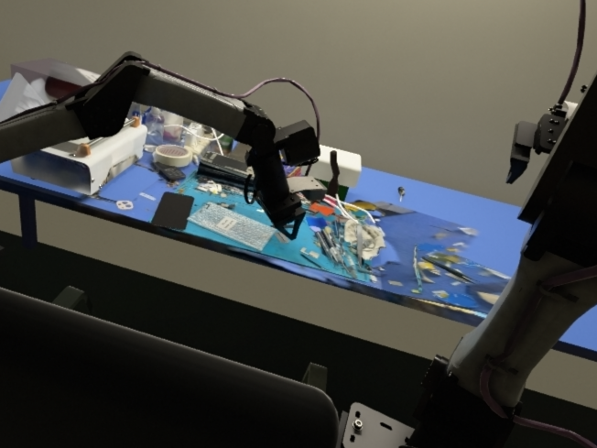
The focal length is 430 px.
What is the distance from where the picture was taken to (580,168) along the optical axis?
0.294 meters

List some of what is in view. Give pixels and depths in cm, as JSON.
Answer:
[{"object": "bubble wrap bag", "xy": [254, 232], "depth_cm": 90.7}, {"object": "black phone screen", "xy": [166, 215], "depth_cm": 87.9}, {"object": "off-white rag", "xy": [366, 252], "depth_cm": 92.3}]

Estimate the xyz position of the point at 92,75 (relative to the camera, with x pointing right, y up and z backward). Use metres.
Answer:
(-0.603, 0.433, -1.173)

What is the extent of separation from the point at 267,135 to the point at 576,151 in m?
0.500

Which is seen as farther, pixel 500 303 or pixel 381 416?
pixel 381 416

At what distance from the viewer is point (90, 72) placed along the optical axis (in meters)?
1.189

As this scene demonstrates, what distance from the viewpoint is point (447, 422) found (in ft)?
1.607

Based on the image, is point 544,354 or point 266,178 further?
point 266,178

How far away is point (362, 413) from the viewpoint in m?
0.559

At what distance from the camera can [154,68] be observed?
62.7 centimetres

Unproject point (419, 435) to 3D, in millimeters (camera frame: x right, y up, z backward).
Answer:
(127, -228, -500)

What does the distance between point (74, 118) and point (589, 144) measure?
0.615 metres

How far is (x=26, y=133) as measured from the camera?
1.962 ft

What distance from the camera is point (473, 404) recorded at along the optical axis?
455mm

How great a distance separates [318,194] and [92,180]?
0.462m

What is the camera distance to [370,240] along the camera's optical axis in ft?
3.134

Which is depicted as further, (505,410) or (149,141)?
(149,141)

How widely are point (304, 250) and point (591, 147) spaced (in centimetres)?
64.9
